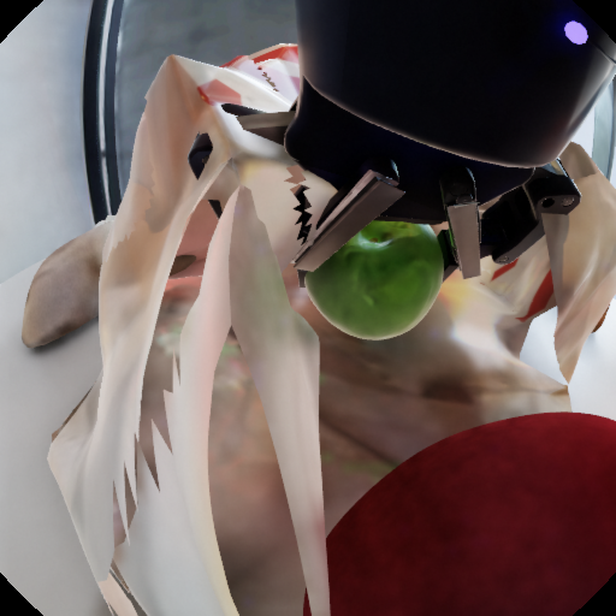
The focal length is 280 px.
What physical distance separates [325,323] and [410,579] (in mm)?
162

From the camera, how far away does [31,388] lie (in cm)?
11.1

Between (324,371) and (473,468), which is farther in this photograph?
(324,371)

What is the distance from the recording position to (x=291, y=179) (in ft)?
0.87

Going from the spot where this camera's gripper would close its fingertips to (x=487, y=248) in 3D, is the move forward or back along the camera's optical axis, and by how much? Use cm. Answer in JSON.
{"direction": "back", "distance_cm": 5.8}

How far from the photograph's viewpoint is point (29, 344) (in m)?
0.13

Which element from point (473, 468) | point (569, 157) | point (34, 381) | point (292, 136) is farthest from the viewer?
point (34, 381)

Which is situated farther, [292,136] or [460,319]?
[460,319]

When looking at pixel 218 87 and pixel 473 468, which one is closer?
pixel 473 468

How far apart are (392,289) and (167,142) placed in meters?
0.11

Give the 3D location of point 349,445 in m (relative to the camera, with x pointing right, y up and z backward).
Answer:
(0.017, -0.057, -0.105)

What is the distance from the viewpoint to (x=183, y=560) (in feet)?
0.04

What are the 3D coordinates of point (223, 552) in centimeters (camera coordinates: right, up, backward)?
(-2.7, -7.8, -6.2)

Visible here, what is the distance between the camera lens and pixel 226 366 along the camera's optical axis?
137mm

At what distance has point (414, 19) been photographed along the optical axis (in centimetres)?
2.1

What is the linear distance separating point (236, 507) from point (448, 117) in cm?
11.9

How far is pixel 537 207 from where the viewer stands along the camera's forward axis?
7.4 centimetres

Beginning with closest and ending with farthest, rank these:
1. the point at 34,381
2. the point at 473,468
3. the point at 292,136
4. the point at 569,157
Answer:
the point at 473,468
the point at 292,136
the point at 569,157
the point at 34,381

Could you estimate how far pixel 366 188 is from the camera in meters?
0.07

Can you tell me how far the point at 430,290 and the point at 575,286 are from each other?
0.07m

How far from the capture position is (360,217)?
0.269 ft

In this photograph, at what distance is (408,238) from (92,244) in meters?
0.23

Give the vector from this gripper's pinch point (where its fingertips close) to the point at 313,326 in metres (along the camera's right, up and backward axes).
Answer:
(-0.034, -0.029, -0.002)

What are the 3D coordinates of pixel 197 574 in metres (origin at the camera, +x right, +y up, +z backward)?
(-0.007, -0.018, -0.012)

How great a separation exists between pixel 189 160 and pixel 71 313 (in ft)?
0.56

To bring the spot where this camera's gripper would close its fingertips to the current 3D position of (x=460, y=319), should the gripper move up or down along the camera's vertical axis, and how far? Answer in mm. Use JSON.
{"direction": "down", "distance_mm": 26}

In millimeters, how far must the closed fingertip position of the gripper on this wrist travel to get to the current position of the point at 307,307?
47
